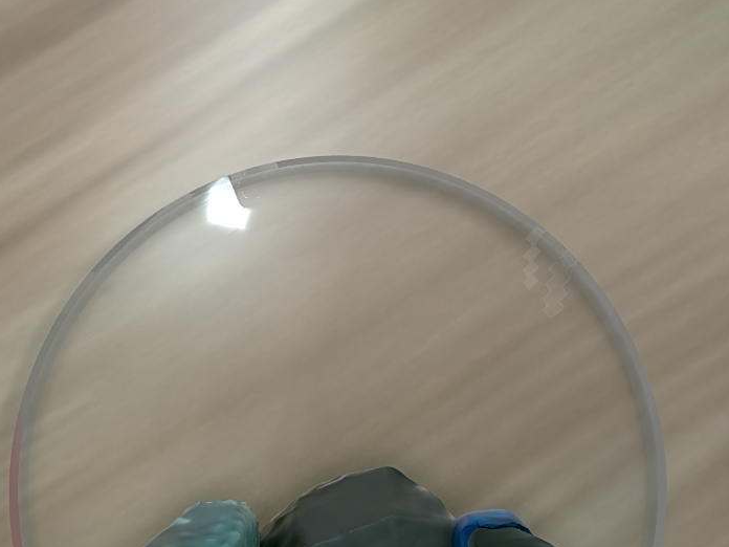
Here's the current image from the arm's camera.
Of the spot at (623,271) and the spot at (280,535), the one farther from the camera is the spot at (623,271).
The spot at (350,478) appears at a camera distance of 12.1 cm.
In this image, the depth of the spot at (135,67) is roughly 15.3 cm.
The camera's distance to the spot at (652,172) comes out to 15.3 cm.
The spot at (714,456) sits 14.7 cm from the camera.
